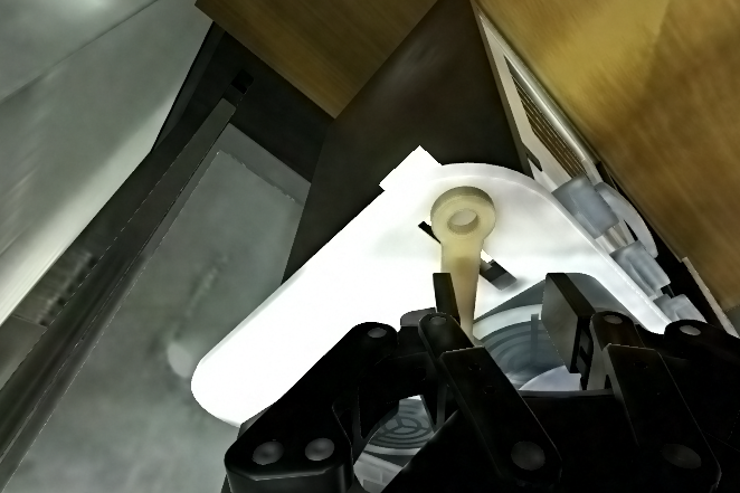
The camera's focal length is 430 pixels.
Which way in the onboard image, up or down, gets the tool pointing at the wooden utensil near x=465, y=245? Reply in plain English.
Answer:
In the picture, up.
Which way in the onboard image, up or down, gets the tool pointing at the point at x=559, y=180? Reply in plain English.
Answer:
In the picture, up.
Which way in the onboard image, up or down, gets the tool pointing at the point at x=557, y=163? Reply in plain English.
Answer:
In the picture, up.
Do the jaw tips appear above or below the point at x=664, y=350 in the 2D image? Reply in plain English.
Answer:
The jaw tips appear above the point at x=664, y=350 in the 2D image.
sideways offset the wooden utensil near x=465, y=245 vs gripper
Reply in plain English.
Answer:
1.0 cm to the left, more or less.
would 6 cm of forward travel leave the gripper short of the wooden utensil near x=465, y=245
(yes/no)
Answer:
No.
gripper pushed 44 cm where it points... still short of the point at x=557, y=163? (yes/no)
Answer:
No.
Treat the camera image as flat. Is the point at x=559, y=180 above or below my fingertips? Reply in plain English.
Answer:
In the camera image, the point at x=559, y=180 is above the fingertips.
